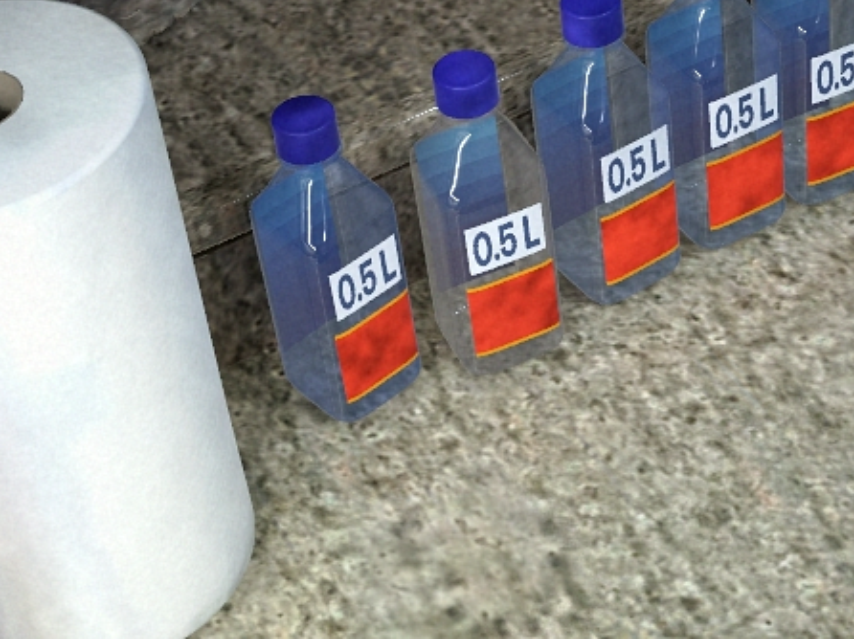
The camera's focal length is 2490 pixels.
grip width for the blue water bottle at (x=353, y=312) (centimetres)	7
